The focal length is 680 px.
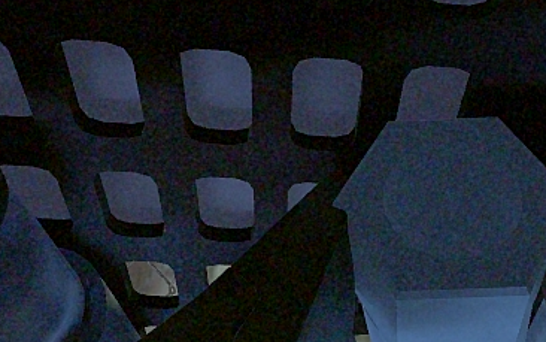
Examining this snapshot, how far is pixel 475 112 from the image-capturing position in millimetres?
98

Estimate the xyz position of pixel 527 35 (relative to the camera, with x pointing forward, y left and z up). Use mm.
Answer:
(86, -34, 18)

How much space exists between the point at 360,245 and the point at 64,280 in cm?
5.5

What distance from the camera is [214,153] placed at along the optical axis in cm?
11.1

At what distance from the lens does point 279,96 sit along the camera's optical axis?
0.099m

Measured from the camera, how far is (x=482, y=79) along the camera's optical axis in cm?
9.3

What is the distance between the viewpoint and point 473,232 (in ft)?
0.379

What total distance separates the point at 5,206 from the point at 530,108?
3.04 inches

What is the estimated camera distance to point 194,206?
0.124 meters

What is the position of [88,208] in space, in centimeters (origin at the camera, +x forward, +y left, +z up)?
(12.6, 3.2, -0.6)

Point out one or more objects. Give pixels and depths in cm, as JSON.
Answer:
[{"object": "grey blue pipe fitting", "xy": [479, 274], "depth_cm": 8.3}]

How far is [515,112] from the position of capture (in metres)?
0.098

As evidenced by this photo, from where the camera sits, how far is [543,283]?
98mm

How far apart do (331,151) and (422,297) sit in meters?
0.033
